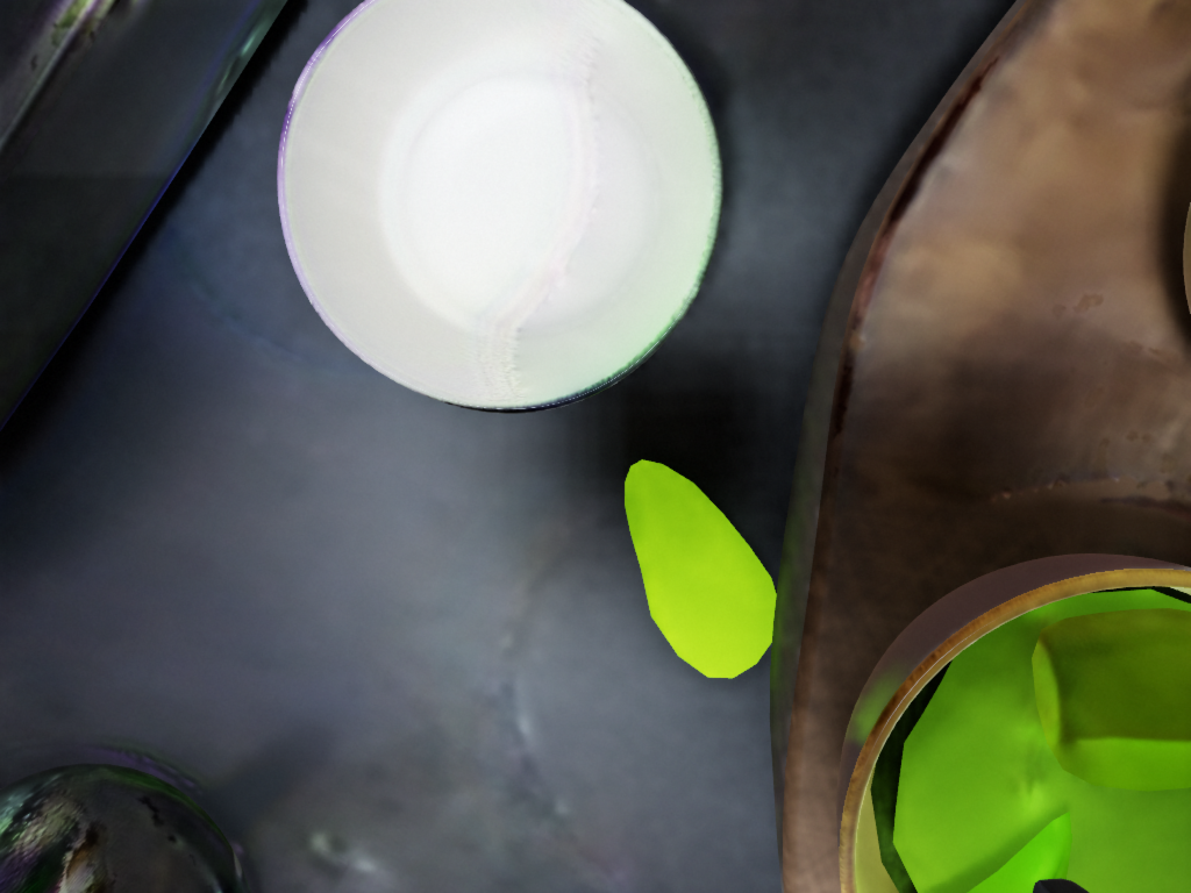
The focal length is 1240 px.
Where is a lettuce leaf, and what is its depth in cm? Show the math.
Position in the image: (712, 561)
Endpoints: (627, 475), (757, 663)
Apparent size = sqrt((757 - 627)^2 + (663 - 475)^2) = 229 px
Actual size: about 6.9 cm
Depth = focal length * actual size / apparent size = 1240 * 6.9 / 229 = 37.4 cm
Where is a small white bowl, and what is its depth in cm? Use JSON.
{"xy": [432, 214], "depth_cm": 36.1}
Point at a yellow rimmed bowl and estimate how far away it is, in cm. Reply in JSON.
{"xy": [1010, 587], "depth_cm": 24.4}
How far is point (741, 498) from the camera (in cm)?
37.1
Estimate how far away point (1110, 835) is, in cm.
25.0
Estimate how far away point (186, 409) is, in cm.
38.1
